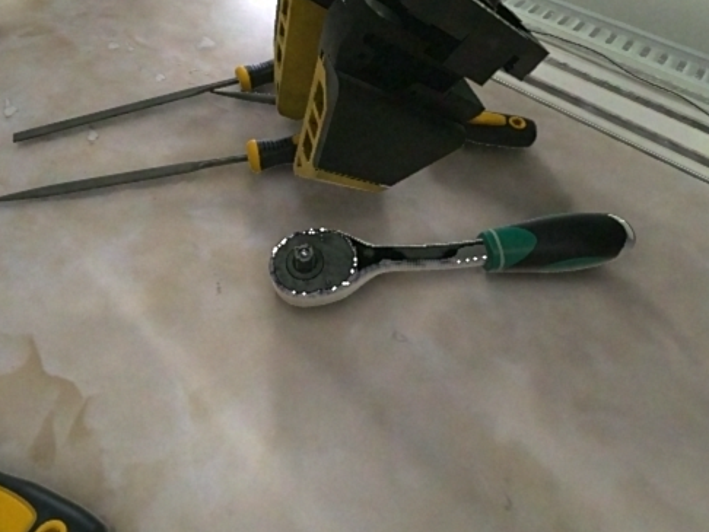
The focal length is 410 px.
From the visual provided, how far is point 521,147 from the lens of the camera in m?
0.214

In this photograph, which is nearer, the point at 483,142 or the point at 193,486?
the point at 193,486

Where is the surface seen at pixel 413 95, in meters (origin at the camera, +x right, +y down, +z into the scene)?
(0.019, -0.058, 0.131)

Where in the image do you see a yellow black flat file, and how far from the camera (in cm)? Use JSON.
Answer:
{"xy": [256, 72], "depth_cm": 21.3}

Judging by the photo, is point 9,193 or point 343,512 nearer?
point 343,512

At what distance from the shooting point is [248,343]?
0.505 ft

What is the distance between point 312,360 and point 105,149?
0.147m

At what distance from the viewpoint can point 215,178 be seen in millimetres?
189

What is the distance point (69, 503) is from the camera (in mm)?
117

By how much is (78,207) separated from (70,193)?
0.010m

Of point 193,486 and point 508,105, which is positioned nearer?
point 193,486

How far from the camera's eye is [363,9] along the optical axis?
101mm

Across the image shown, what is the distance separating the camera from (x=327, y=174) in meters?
0.146

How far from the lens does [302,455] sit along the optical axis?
0.140 m

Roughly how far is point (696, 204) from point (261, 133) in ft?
0.716

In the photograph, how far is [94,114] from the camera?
195 mm

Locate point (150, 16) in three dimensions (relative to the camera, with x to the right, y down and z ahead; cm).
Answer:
(-14.0, -17.2, 25.0)

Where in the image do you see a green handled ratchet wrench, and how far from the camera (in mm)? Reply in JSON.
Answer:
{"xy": [299, 270], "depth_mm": 153}

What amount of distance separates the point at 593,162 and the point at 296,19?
0.167 m
